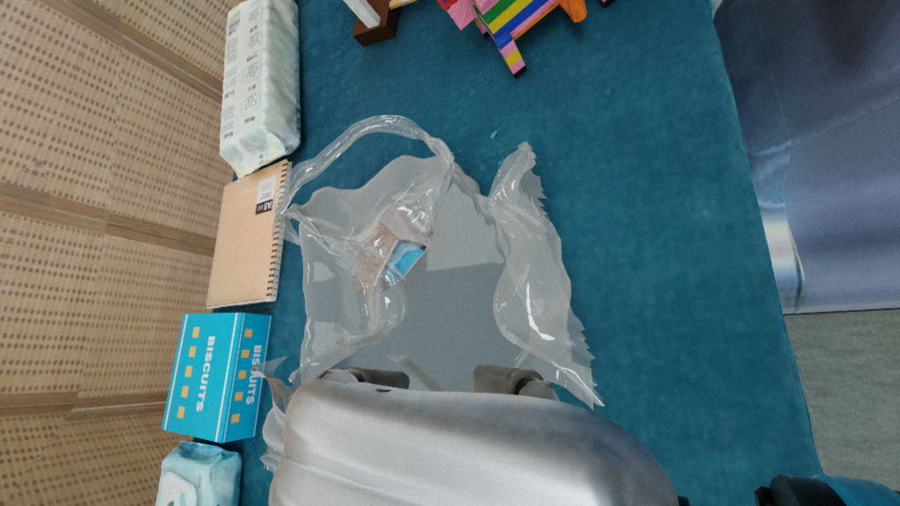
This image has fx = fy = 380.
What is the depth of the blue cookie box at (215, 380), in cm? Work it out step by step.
Real size ≈ 15.9 cm
Opposite edges: (207, 439), (225, 312)
Size in the image = √((225 − 207)² + (439 − 312)²) = 128 px
Distance = focal length × real size ÷ size in the image = 380 × 15.9 ÷ 128 = 47.2 cm
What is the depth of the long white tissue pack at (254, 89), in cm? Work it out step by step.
Real size ≈ 12.5 cm
Opposite edges: (223, 89), (299, 89)
Size in the image = 299 − 223 = 76 px
Distance = focal length × real size ÷ size in the image = 380 × 12.5 ÷ 76 = 62.5 cm
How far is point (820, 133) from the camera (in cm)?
46.0
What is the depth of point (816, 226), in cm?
60.6
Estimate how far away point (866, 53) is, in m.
0.398
